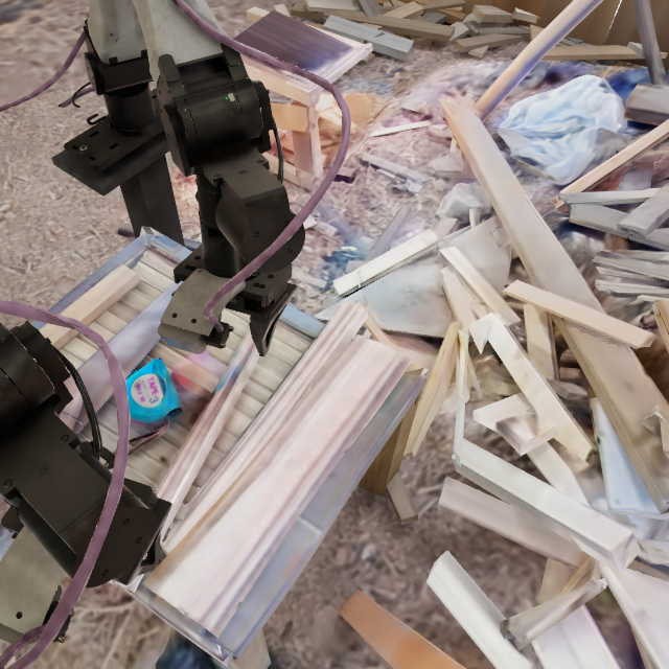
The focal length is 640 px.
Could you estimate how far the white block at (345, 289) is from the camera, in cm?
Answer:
123.7 centimetres
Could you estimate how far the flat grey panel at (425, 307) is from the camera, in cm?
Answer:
117.0 centimetres
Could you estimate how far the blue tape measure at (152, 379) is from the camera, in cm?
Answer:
66.4 centimetres
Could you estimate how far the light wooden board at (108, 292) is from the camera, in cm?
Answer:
75.5 centimetres
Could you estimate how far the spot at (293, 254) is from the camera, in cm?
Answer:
53.5 centimetres
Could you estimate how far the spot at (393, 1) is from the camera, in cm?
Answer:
189.8 centimetres
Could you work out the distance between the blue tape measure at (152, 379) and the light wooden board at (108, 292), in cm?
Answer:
15.5 centimetres
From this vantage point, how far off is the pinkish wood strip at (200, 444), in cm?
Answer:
65.5 centimetres
